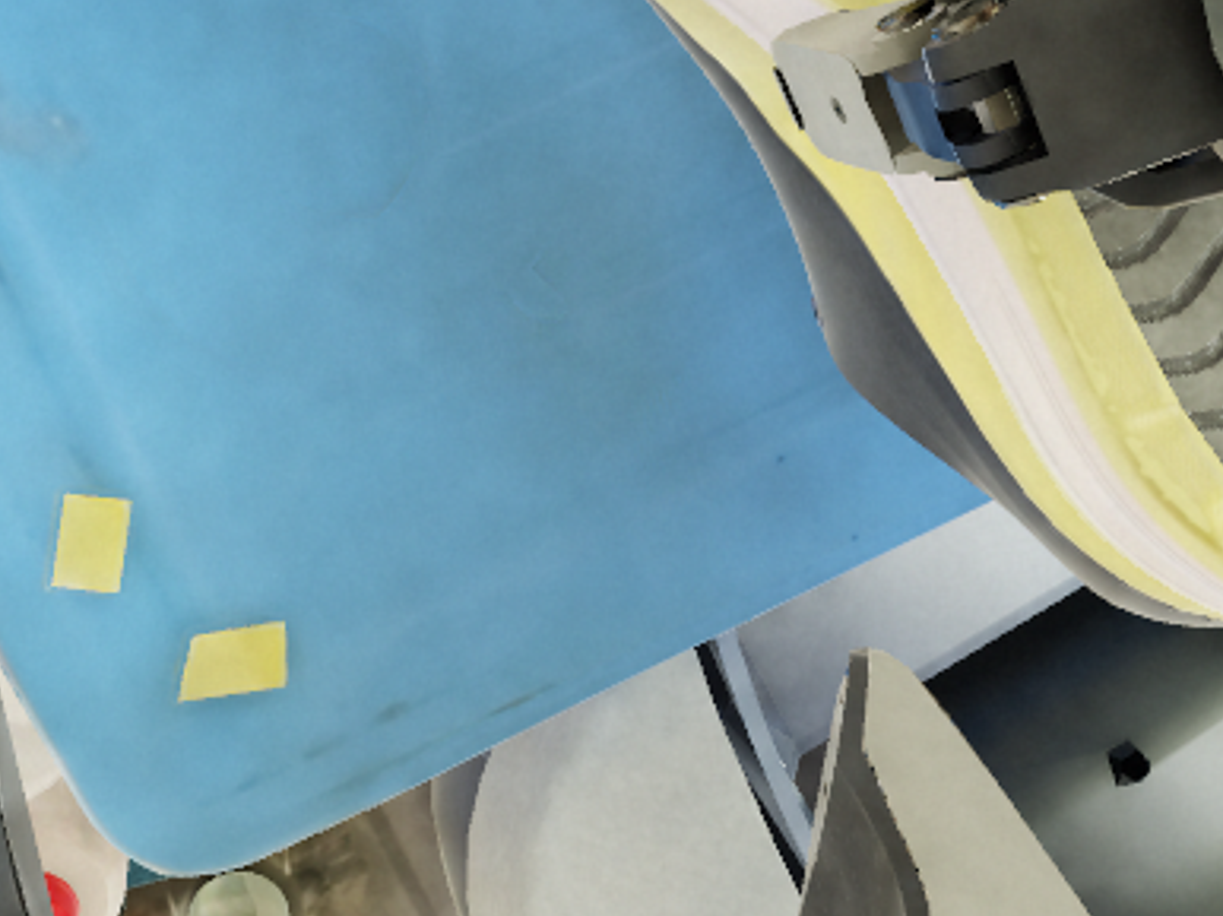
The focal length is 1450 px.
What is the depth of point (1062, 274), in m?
0.212
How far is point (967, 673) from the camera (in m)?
0.747
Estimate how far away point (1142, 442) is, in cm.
20.8
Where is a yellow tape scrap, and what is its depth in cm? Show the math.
Position in the image: (251, 654)
Edge pixels: (187, 668), (285, 653)
Size in pixels = sqrt((285 - 187)**2 + (668 - 653)**2) = 99 px
True size ~ 2.5 cm
Distance from the camera = focal length * true size / size in pixels = 1450 * 2.5 / 99 = 36.6 cm
